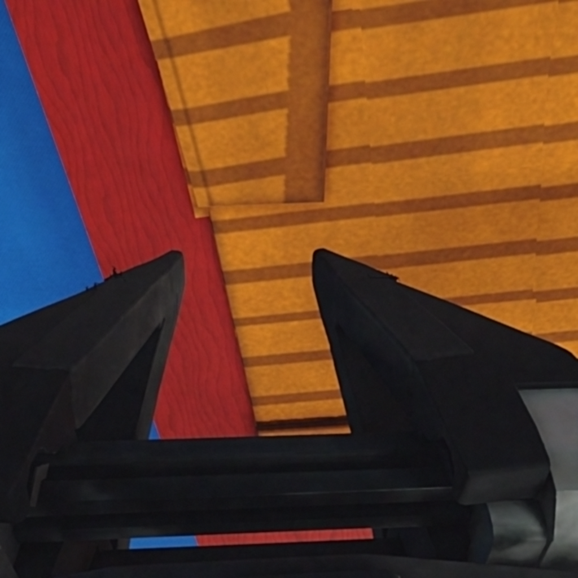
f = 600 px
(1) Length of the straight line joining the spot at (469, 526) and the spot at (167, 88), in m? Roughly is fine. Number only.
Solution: 0.20
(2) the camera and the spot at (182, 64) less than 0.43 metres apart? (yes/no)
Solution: yes
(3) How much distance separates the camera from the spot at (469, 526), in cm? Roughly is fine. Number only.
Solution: 9
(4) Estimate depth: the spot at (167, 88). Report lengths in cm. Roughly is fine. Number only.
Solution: 23
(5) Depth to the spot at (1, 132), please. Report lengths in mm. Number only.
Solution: 324
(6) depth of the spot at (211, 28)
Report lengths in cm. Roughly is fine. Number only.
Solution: 22
